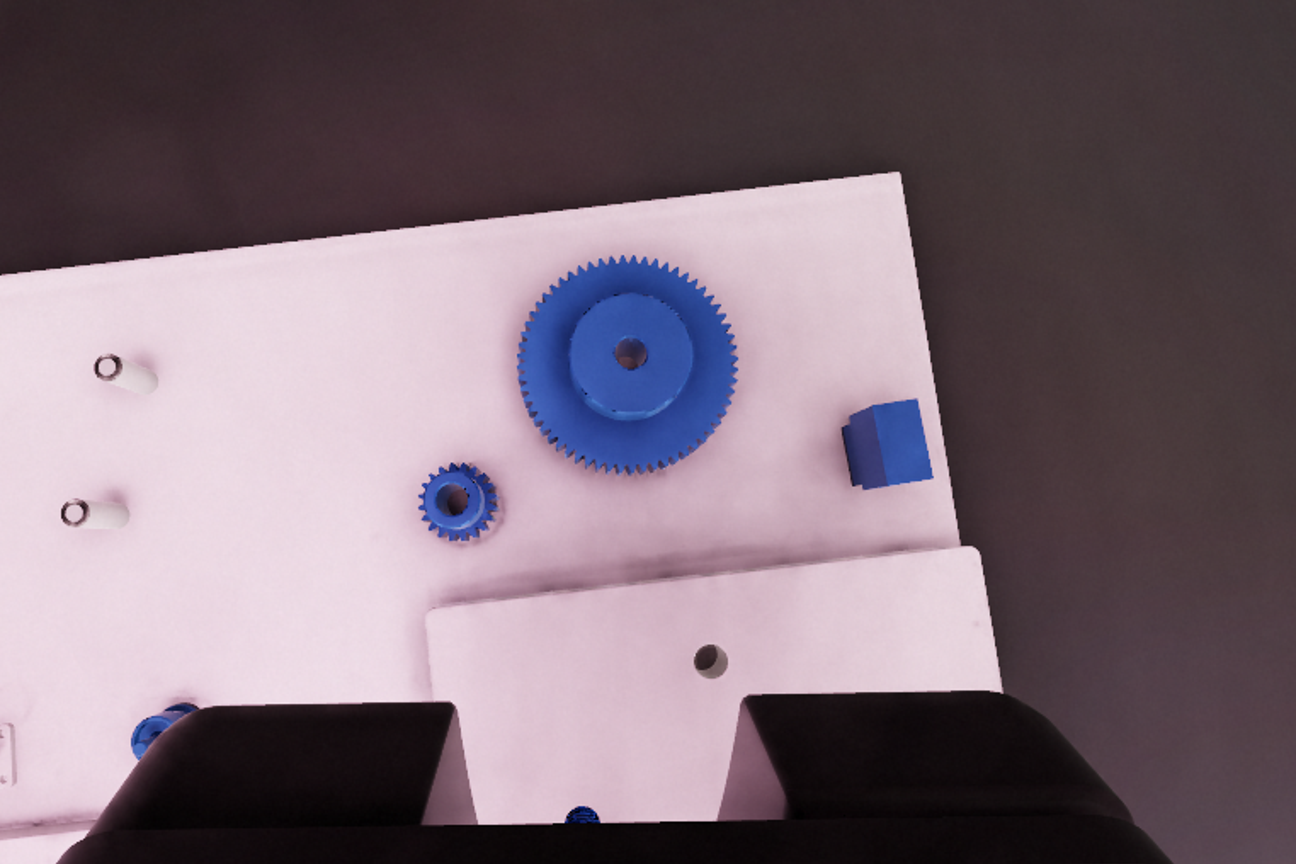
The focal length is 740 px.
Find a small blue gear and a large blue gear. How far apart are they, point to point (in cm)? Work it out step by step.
Small blue gear: at (463, 529), depth ≈ 20.4 cm
Large blue gear: at (562, 393), depth ≈ 20.8 cm
Gap in the image plane ≈ 4.7 cm
Depth gap = 20.8 - 20.4 = 0.4 cm
Distance = √(gap in the image plane² + depth gap²) = √(4.7² + 0.4²) = 4.7 cm
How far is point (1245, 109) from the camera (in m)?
0.23
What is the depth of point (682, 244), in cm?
22.2
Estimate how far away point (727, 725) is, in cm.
19.6
